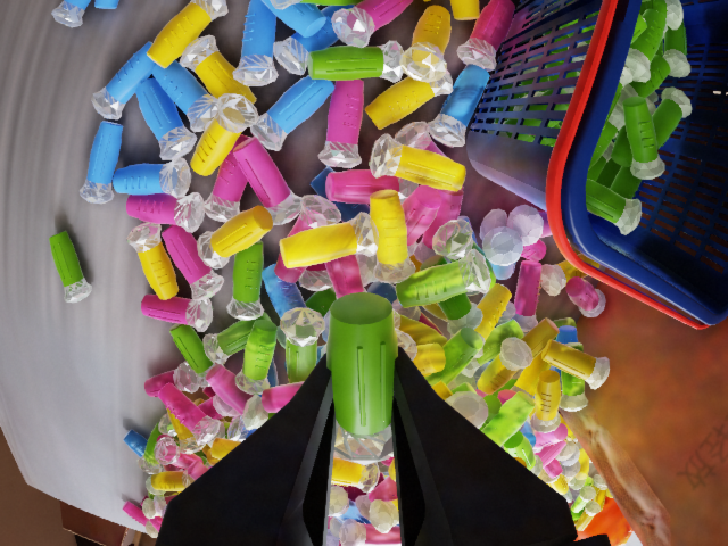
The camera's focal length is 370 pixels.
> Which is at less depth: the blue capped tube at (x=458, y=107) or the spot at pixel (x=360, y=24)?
The spot at pixel (x=360, y=24).
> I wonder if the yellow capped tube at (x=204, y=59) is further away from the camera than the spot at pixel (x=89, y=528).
No.
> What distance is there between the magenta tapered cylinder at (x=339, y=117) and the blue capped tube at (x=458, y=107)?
7.2 centimetres.
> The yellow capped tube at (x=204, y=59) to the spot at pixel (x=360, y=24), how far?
9.1 centimetres.
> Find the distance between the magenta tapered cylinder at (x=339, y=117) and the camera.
20.0 centimetres.
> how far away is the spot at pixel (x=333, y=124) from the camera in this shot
20.3 centimetres.
